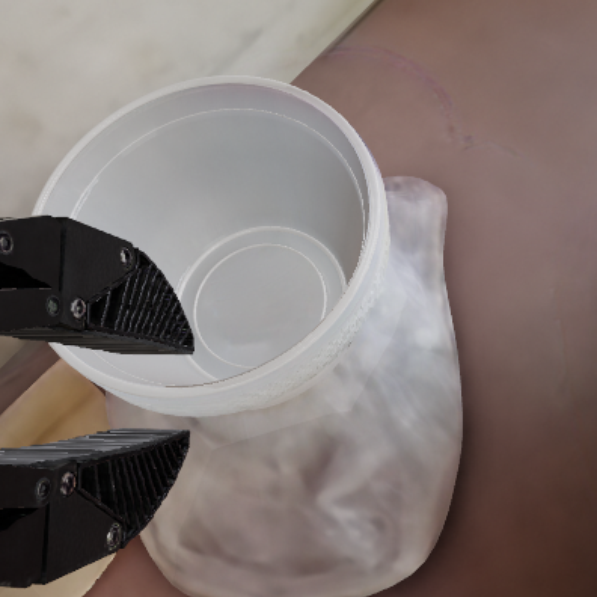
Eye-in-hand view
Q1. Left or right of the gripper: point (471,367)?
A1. right

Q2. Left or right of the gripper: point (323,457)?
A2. right

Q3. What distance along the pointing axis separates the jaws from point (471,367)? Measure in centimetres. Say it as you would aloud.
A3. thirteen centimetres

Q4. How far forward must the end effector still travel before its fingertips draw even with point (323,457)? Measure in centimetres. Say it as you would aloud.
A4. nine centimetres

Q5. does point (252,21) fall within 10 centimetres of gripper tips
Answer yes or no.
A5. no

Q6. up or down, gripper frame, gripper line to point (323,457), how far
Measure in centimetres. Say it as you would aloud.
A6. down by three centimetres

